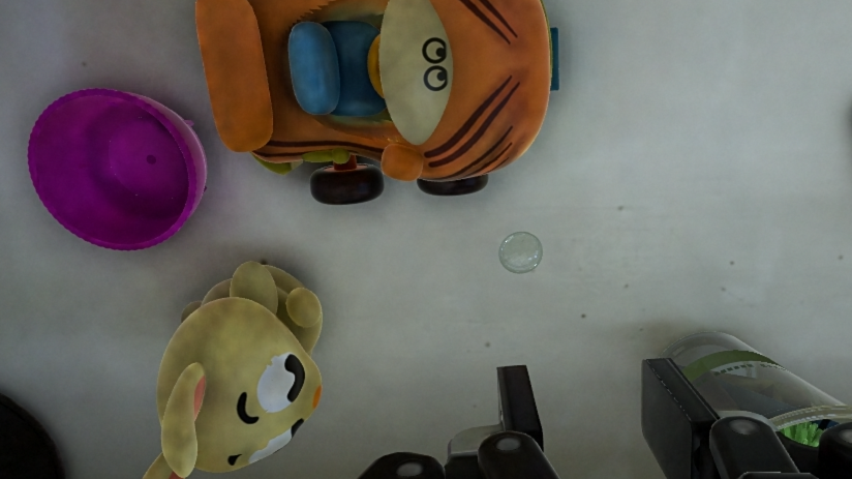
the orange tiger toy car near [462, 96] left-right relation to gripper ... left
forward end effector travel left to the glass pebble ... 13 cm
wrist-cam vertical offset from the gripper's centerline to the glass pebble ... 1 cm up
